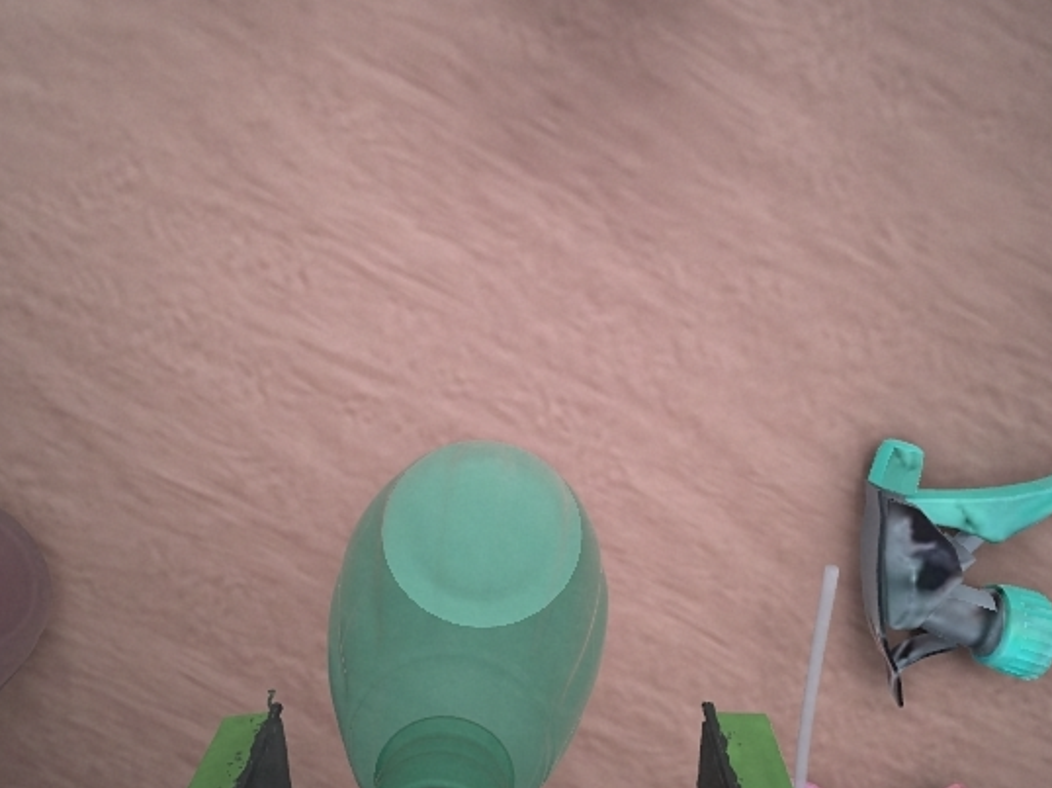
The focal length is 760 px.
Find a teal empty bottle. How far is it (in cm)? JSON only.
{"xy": [446, 677], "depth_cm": 15.8}
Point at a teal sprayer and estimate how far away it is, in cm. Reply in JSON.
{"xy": [916, 579], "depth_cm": 26.0}
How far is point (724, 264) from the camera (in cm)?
25.9
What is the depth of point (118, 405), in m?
0.269
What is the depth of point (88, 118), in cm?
25.0
